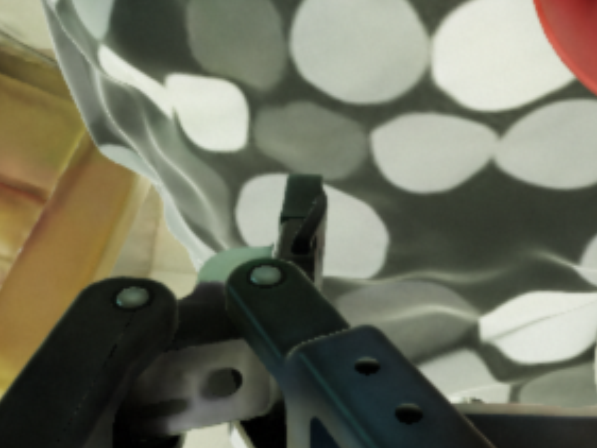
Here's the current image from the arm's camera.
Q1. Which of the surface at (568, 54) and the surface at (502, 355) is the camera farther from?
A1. I think the surface at (502, 355).

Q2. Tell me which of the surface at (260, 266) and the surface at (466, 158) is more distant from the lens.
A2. I think the surface at (466, 158).

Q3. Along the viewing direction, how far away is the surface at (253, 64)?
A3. The camera is 310 mm from the surface at (253, 64).

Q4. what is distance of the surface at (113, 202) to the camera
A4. Somewhere near 1368 mm.

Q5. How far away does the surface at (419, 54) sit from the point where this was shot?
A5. Close to 276 mm.

